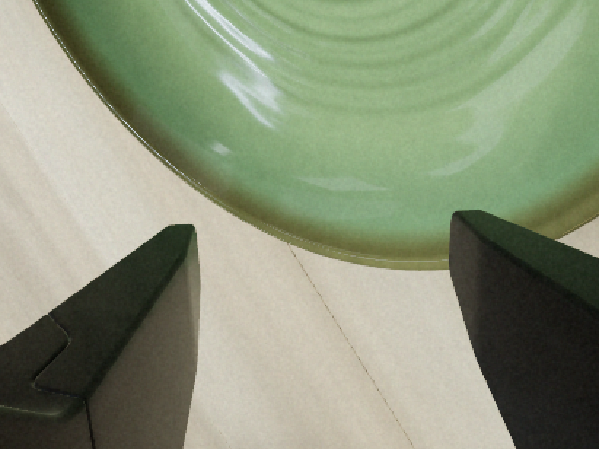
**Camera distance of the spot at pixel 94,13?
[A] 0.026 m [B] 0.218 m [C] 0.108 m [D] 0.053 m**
[B] 0.218 m

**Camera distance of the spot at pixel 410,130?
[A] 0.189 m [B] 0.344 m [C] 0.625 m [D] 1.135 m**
[A] 0.189 m

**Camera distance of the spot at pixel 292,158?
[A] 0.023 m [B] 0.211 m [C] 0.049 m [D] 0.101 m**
[B] 0.211 m

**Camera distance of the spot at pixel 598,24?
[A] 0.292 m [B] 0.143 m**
[B] 0.143 m

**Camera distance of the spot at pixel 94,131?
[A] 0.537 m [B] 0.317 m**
[B] 0.317 m

